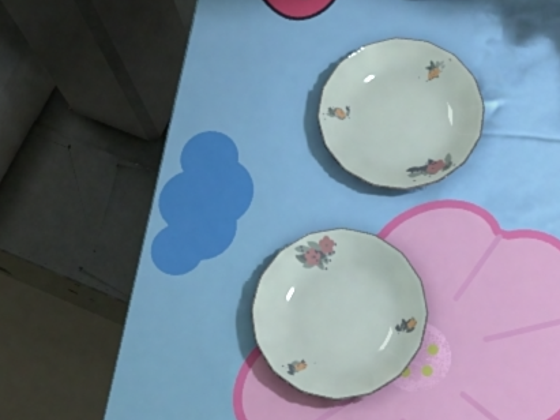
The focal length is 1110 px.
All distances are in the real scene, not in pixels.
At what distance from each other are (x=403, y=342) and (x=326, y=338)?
0.052 m

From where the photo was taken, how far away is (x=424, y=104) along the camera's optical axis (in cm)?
78.6

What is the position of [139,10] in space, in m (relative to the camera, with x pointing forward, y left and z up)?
(1.139, 0.142, 0.203)

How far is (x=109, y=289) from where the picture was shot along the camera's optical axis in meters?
1.263

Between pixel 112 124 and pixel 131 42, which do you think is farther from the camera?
pixel 112 124

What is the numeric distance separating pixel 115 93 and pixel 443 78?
0.523 meters

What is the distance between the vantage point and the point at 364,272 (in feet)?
2.455

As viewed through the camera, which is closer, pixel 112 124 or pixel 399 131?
pixel 399 131

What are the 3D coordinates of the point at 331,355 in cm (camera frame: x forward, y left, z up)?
(73.2, -3.4, -9.6)

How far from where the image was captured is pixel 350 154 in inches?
30.42

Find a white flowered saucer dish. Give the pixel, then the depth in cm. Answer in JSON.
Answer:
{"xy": [367, 108], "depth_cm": 79.0}

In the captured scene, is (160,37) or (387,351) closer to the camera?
(387,351)

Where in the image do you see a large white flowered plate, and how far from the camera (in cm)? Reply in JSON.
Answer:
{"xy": [349, 342], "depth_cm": 73.4}

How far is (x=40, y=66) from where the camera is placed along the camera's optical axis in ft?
4.293

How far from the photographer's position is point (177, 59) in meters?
1.286

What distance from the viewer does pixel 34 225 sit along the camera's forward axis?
4.264 ft

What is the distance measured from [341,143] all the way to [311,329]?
0.433 feet

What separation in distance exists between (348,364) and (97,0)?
0.482m

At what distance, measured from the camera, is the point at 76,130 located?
1.338 meters
